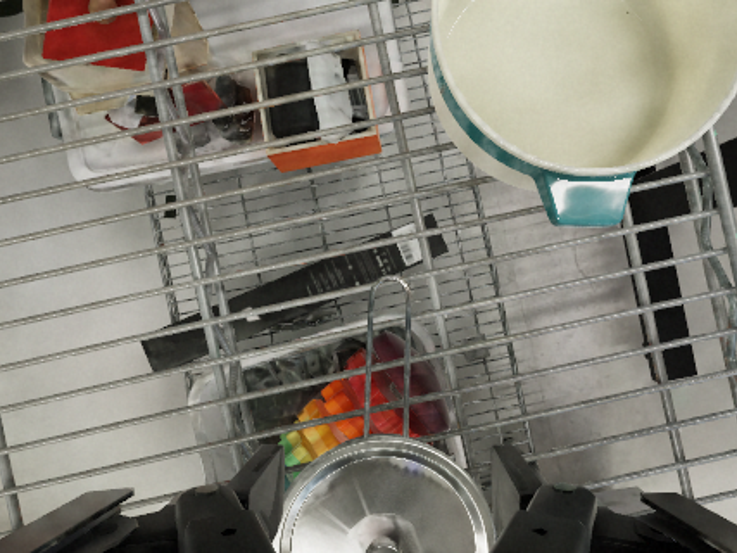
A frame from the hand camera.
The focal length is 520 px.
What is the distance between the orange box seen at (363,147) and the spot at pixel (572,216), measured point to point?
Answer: 46.2 cm
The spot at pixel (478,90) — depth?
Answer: 25.3 cm
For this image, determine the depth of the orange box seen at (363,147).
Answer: 63.3 cm
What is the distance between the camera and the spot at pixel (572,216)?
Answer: 19.9 cm
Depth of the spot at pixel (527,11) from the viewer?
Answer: 25.3 cm
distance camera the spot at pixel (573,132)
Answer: 25.1 cm
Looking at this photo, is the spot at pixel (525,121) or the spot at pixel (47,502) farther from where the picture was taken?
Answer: The spot at pixel (47,502)
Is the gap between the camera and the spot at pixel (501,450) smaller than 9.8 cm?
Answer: Nope
